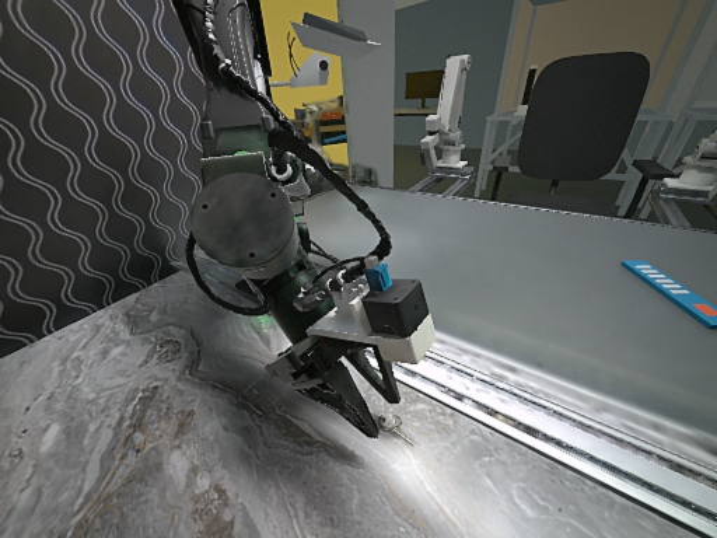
[request] the key located at (384, 428) further than 64 centimetres from cam
Reply YES or NO.
[reply] NO.
[request] i need the depth for the flat blue block located at (681, 300)
Tell me briefly.
[reply] Close to 38.2 centimetres.
[request] Hey, which is nearer the camera, the point at (692, 430) or the point at (115, 371)? Answer in a sentence.
[reply] The nearer one is the point at (692, 430).
[request] From where this photo was taken, how far away is the point at (191, 307)? Tell me briefly.
[reply] Around 45.1 centimetres.
[request] Which sits further from the lens, the point at (247, 514) or the point at (17, 342)? Tell me briefly.
[reply] Farther: the point at (17, 342)
[request] Which one is farther, camera-wise: the point at (254, 460) or the point at (52, 31)? Tell me briefly.
[reply] Probably the point at (52, 31).
[request] Please determine how far apart the key located at (384, 428) and the flat blue block located at (681, 300) are. Tell me briefly.
[reply] roughly 44.4 centimetres
